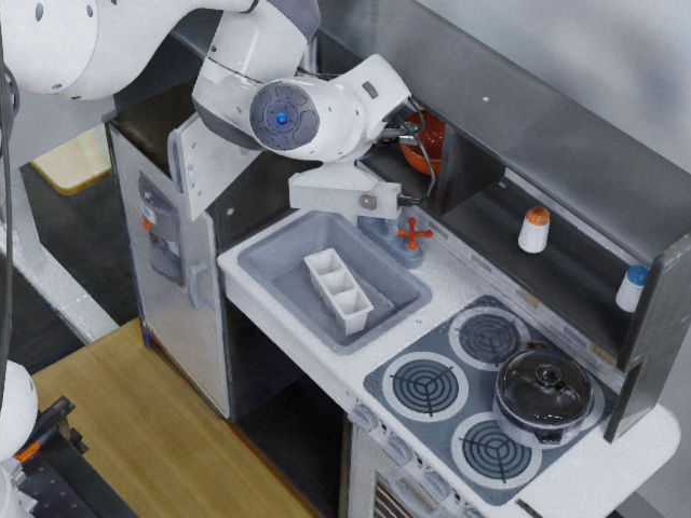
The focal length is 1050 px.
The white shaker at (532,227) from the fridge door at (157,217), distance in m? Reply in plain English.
The fridge door at (157,217) lies at a distance from the white shaker at (532,227) of about 0.63 meters.

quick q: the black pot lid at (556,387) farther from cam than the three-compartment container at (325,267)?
No

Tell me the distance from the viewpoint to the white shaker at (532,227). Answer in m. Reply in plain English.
From the lens, the white shaker at (532,227) is about 1.29 meters away.

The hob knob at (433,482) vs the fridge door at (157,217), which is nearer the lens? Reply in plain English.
Of the hob knob at (433,482) and the fridge door at (157,217), the camera is closer to the hob knob.

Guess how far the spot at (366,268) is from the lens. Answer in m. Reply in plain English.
The camera sees the spot at (366,268) at a depth of 1.62 meters.

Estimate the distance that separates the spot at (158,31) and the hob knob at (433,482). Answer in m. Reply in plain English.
A straight line from the spot at (158,31) to the hob knob at (433,482) would be 0.72 meters long.

